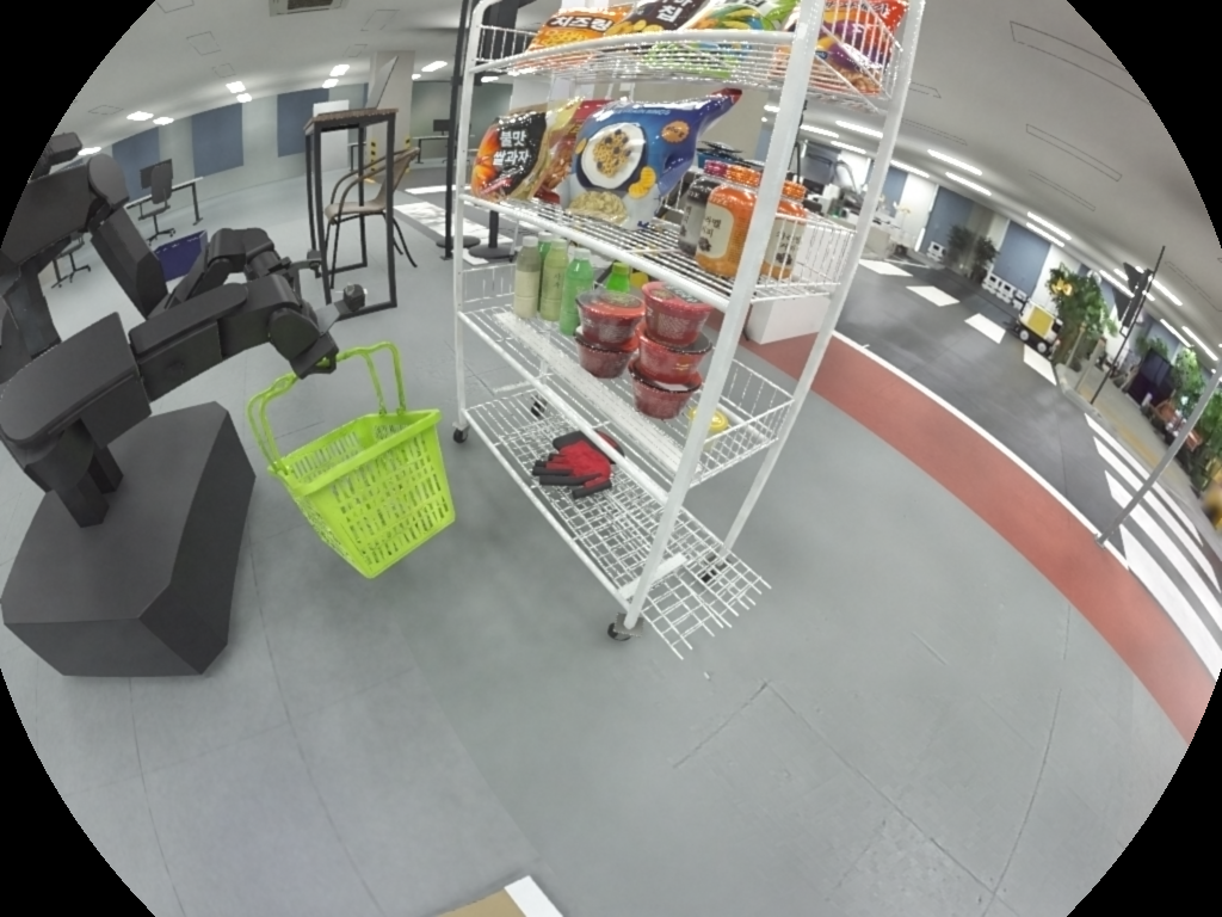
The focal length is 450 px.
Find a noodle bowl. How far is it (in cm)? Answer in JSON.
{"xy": [673, 359], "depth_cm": 62.2}
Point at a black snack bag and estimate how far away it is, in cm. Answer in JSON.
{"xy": [525, 153], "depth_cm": 64.5}
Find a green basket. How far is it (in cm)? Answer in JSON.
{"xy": [318, 503], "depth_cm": 51.2}
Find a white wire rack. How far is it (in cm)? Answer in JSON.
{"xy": [624, 623], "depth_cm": 76.1}
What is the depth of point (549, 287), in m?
0.881
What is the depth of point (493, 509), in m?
1.004
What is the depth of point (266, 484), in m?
0.925
